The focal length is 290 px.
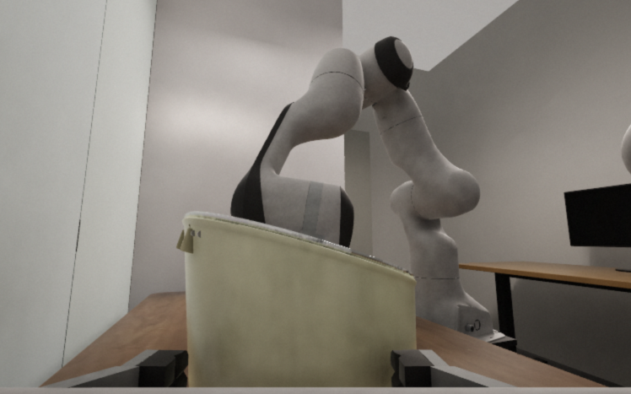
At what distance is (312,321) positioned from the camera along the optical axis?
0.106 metres

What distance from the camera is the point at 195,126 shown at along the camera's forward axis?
1002mm

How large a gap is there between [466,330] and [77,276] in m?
0.790

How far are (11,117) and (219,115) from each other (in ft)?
2.362

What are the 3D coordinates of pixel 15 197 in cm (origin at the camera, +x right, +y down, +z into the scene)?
(-37.5, 0.1, 35.8)

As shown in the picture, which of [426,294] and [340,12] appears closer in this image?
[426,294]

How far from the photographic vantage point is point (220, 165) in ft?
3.319

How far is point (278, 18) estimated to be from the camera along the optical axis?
1165mm

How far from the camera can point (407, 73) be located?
60.5 cm

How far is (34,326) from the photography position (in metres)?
0.409

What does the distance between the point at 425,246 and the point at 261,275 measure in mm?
632

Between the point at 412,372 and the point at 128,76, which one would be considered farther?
the point at 128,76

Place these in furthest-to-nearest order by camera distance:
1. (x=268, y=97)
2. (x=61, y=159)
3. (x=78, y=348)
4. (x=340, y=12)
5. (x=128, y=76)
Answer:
(x=340, y=12)
(x=268, y=97)
(x=128, y=76)
(x=78, y=348)
(x=61, y=159)

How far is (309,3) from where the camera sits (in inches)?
48.10

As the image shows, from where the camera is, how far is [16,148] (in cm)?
35.5

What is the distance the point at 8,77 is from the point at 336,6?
124.6 centimetres

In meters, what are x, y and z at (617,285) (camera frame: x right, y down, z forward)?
(1.275, 0.374, 1.221)

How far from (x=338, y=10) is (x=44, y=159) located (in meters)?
1.248

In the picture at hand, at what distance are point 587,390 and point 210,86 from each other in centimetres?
115.7

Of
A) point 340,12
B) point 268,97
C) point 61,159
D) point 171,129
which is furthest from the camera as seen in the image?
point 340,12

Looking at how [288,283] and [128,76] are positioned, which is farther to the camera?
[128,76]

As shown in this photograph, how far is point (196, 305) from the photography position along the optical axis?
12.2cm

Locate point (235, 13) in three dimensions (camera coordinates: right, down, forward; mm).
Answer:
(-307, -709, 1108)
